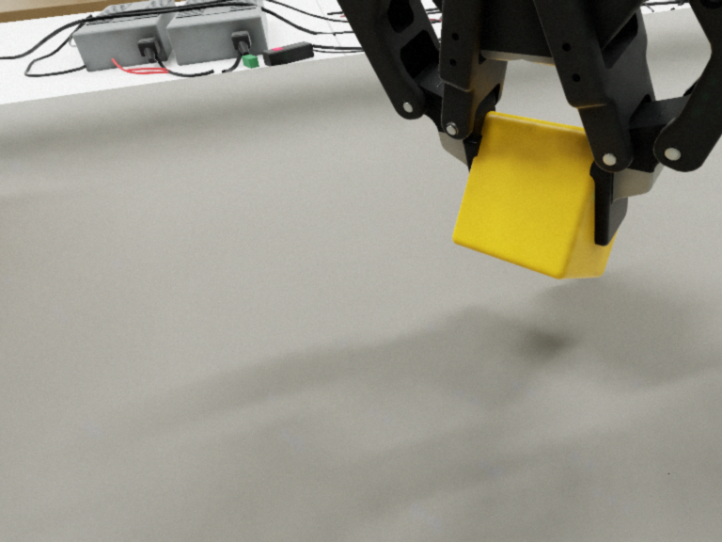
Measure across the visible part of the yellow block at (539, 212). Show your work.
Actual size ≈ 5.1 cm
Edges: (525, 267), (564, 124)
Size in the image = √((564 − 525)² + (267 − 124)²) = 148 px
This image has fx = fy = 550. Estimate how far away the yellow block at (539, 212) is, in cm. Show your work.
Depth = focal length × actual size ÷ size in the image = 550 × 5.1 ÷ 148 = 19.0 cm
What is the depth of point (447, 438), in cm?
19.8
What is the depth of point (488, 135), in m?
0.202
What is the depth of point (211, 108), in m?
0.538
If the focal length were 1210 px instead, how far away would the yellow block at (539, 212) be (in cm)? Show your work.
Depth = focal length × actual size ÷ size in the image = 1210 × 5.1 ÷ 148 = 41.7 cm
